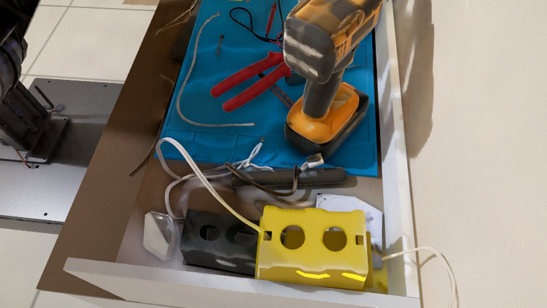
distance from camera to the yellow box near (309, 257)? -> 12.9 inches
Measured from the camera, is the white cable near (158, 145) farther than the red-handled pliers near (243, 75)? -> no
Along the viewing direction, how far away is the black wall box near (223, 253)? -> 14.9 inches
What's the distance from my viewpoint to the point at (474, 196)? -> 10.2 inches
